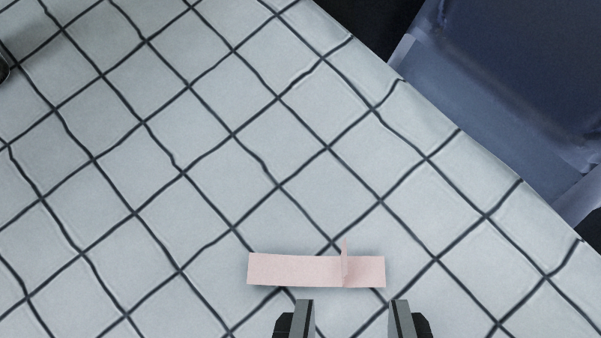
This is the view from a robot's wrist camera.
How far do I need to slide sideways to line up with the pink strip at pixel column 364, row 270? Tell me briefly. Something like 0.3 inches right.
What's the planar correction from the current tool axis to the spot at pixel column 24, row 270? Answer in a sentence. The sideways and vertical offset from the gripper's axis to the spot at pixel column 24, row 270 is 7.6 inches left and 0.9 inches down.
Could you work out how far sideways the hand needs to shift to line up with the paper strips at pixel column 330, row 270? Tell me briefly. Probably 0.4 inches left.
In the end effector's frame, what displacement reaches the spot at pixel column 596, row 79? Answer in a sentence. Travel 7.8 inches right, 2.8 inches up and 8.1 inches forward.
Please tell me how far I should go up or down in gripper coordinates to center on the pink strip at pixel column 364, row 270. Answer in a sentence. The gripper's vertical error to the pink strip at pixel column 364, row 270, expressed in its own frame, is 0.5 inches down.
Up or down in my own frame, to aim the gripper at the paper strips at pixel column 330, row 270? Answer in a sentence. In gripper coordinates, the vertical direction toward the paper strips at pixel column 330, row 270 is down.
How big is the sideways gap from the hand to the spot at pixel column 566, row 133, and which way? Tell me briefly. Approximately 8.5 inches right.
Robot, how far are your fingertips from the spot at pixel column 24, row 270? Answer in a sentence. It measures 8.1 inches.
